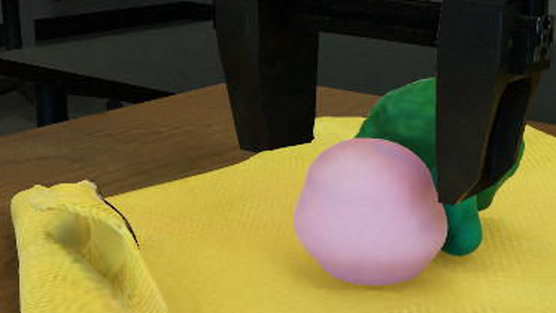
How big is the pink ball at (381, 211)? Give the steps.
Physical size ≈ 4.0 cm
Edges: (295, 211), (444, 211)
Apparent size = 444 − 295 = 149 px
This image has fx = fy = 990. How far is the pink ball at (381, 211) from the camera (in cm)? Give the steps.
Depth = focal length × physical size ÷ apparent size = 990 × 4.0 ÷ 149 = 26.6 cm
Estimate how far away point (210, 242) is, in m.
0.298
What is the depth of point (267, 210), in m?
0.328
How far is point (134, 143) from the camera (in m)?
0.405
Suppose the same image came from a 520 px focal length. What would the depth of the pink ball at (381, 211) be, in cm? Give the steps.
Depth = focal length × physical size ÷ apparent size = 520 × 4.0 ÷ 149 = 14.0 cm
